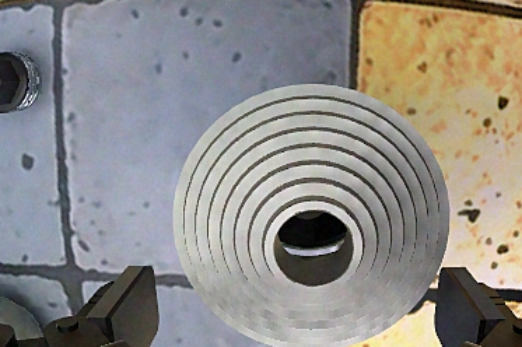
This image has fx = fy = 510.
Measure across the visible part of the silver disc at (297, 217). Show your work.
Physical size ≈ 7.4 cm
Opposite edges: (173, 217), (448, 217)
Size in pixels = 448 - 173 = 275 px
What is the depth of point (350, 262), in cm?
11.8
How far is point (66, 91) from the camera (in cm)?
24.2
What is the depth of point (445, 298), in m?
0.14
